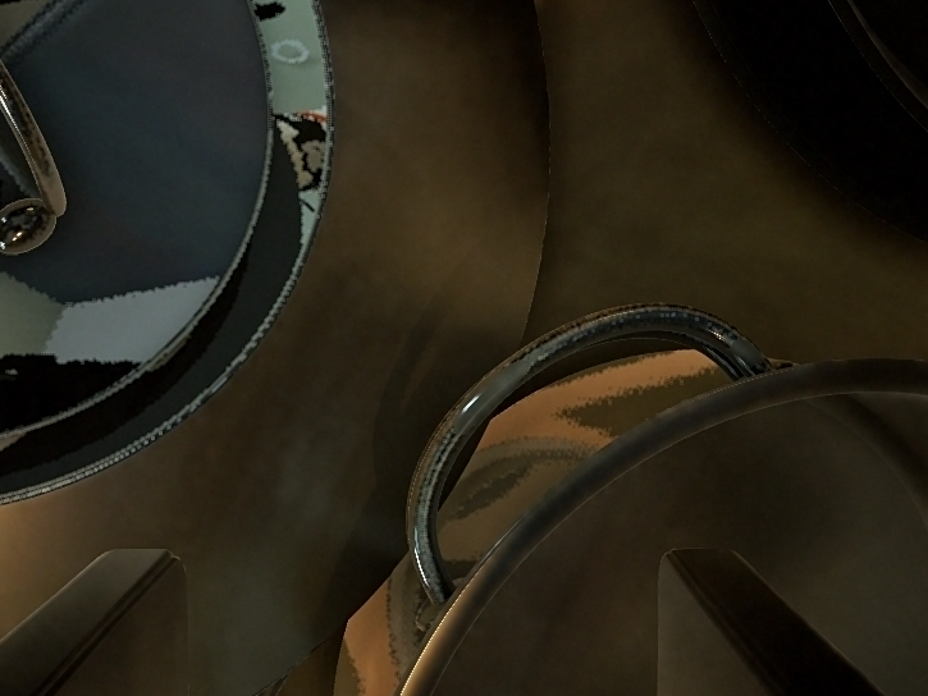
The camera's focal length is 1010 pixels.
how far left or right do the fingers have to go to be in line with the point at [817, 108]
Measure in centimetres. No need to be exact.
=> right: 11
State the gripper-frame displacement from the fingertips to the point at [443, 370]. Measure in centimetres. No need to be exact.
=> right: 0, then up: 1, then forward: 14
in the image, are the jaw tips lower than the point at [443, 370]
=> yes
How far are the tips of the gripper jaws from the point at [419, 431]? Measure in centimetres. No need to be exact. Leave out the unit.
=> 14
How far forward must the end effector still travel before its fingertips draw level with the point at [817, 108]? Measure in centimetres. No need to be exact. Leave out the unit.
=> 20
